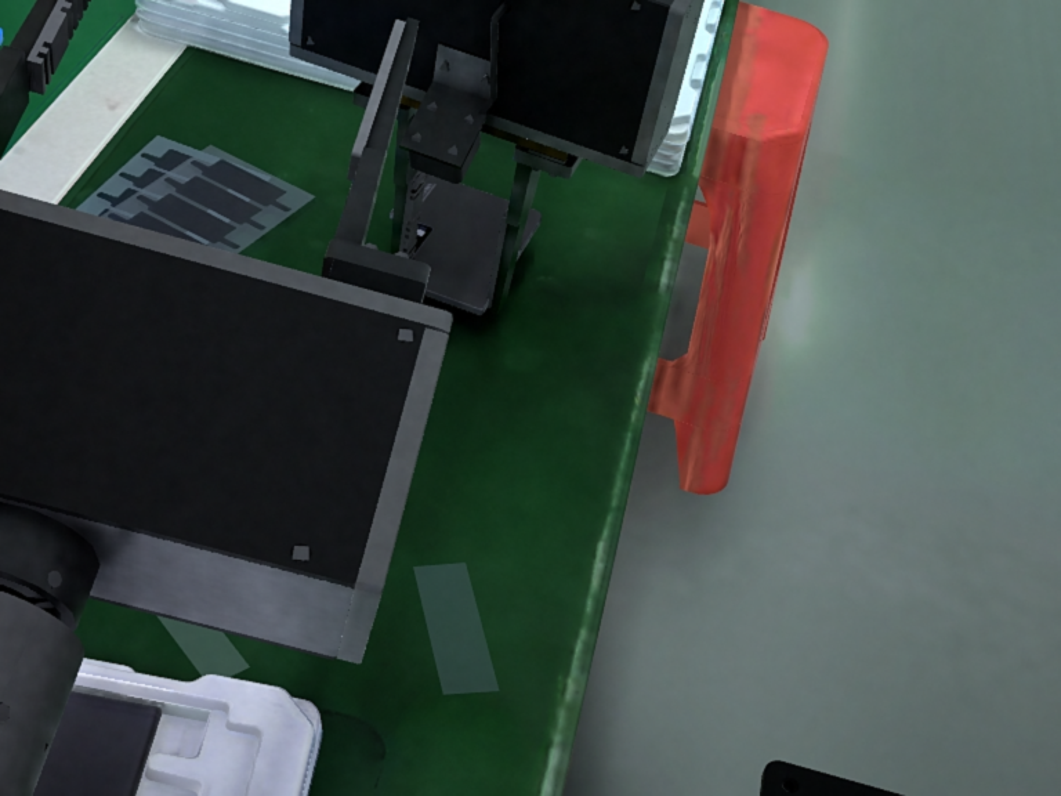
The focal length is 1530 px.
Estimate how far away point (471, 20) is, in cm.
60.6
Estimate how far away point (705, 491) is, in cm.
175.5
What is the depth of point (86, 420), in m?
0.34
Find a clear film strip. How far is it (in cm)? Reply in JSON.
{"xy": [469, 650], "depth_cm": 57.9}
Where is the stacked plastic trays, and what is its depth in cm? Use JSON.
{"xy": [294, 71], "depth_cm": 86.8}
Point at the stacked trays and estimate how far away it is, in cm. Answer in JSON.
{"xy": [227, 40], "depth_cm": 86.3}
